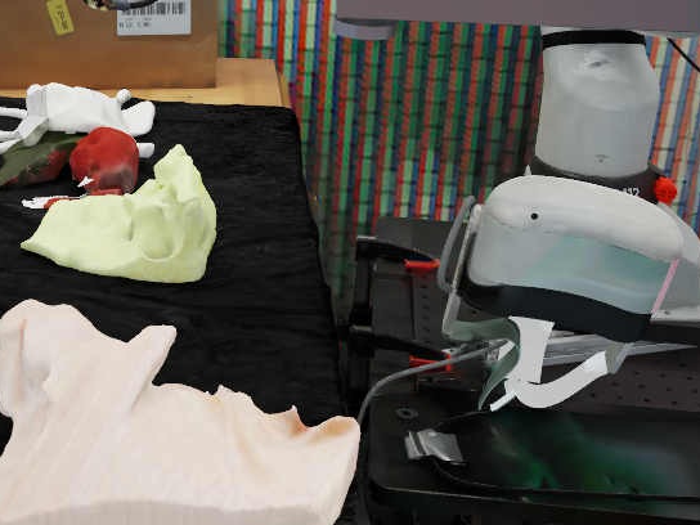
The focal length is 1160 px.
the yellow-green cloth @ 129,246 or the white rounded block @ 508,269 nearer to camera
white rounded block
Is the breadth of the white rounded block @ 508,269 smaller than 7 centimeters?
no
Distance from the white cloth @ 40,116 to the pale cloth @ 61,475, in cm?
69.3
